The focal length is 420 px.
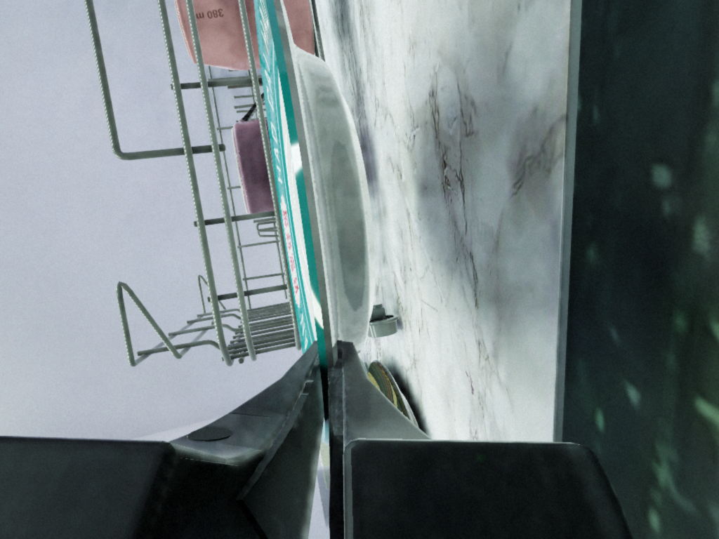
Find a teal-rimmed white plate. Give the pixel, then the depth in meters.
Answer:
(308, 131), 0.108 meters

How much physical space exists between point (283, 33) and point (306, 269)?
17.4 cm

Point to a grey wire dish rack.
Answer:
(225, 349)

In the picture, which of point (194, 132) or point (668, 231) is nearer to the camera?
point (668, 231)

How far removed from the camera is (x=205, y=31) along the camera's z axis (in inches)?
14.28

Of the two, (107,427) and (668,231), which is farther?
(107,427)

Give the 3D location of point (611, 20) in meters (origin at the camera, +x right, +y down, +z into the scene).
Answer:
(0.070, -0.069, 0.116)

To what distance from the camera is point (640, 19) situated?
0.11 meters

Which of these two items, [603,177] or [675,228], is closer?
[675,228]

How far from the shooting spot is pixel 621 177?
0.401 feet

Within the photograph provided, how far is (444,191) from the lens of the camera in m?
0.25

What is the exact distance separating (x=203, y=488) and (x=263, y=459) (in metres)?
0.02

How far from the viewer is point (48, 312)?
82.5 centimetres

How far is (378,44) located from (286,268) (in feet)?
0.61

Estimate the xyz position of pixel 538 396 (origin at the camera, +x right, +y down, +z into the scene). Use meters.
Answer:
(0.079, 0.056, 0.185)

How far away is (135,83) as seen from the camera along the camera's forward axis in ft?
2.49

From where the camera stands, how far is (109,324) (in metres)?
0.86

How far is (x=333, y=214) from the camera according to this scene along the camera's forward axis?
0.13m

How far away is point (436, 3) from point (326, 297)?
0.19m
